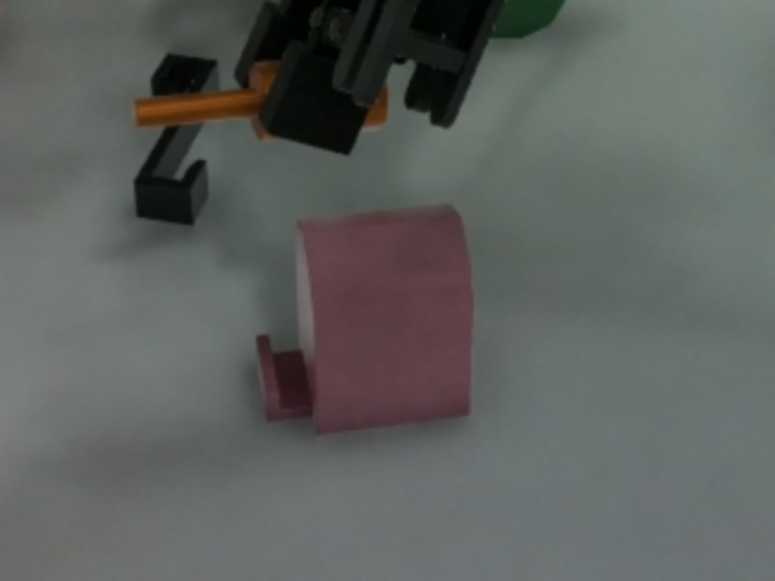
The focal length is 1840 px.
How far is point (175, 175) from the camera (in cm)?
40.4
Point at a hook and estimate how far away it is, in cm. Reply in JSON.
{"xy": [178, 202], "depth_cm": 38.5}
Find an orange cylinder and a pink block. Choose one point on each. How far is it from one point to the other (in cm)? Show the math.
Orange cylinder: pixel (249, 106), depth ~ 36.0 cm
Pink block: pixel (367, 276), depth ~ 32.6 cm
Gap across the image ~ 4.0 cm
Depth gap = 36.0 - 32.6 = 3.4 cm
Total distance = sqrt(gap across the image**2 + depth gap**2) = sqrt(4.0**2 + 3.4**2) = 5.2 cm
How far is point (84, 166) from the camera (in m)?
0.405
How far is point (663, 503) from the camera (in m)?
0.331
